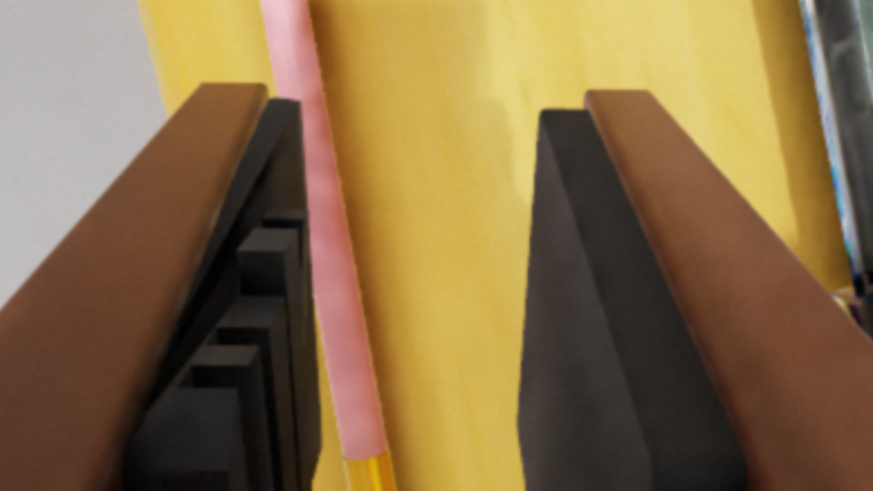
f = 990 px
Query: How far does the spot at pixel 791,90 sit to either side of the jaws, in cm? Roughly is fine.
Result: Estimate: 5 centimeters to the right.
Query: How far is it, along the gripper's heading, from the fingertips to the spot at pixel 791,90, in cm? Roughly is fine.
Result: Still 6 centimeters.
